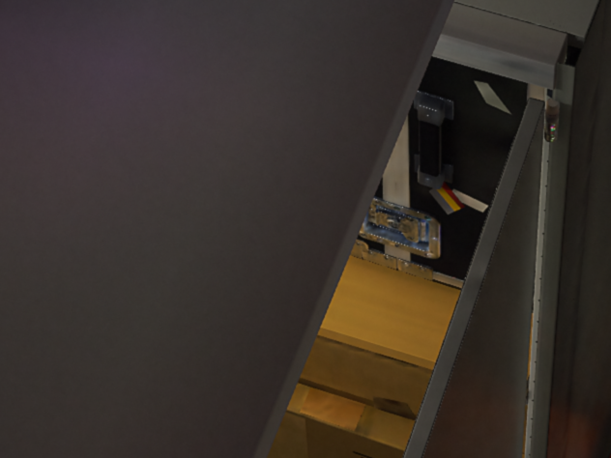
[INFO] depth to the spot at pixel (562, 305): 3.22 m
[INFO] the spot at pixel (491, 1) distance from viewpoint: 2.82 m
[INFO] deeper of the spot at pixel (402, 432) and the spot at pixel (569, 137): the spot at pixel (402, 432)
[INFO] camera-to-spot at pixel (554, 388) distance: 3.38 m
[INFO] est. distance the spot at pixel (562, 305) to the spot at pixel (569, 137): 0.38 m
[INFO] the spot at pixel (502, 330) distance from viewpoint: 2.97 m
[INFO] the spot at pixel (450, 258) depth estimate: 3.46 m
[INFO] line length the spot at pixel (450, 258) to the spot at pixel (554, 388): 0.21 m
